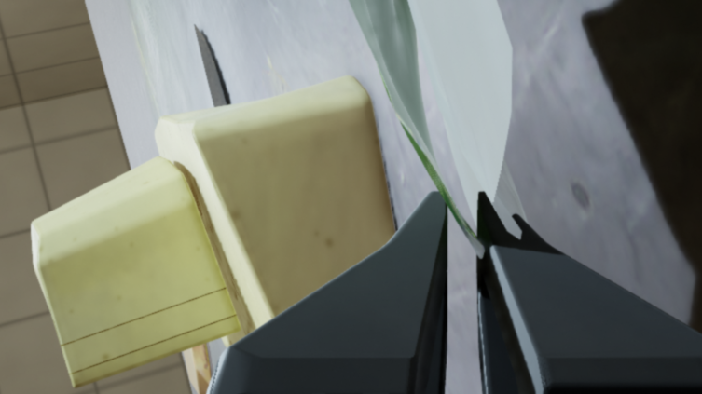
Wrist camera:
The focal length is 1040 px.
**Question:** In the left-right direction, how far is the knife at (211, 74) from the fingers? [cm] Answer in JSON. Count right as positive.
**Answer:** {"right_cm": -13.5}

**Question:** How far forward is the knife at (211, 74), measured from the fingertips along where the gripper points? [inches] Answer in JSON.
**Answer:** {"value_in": 15.3}

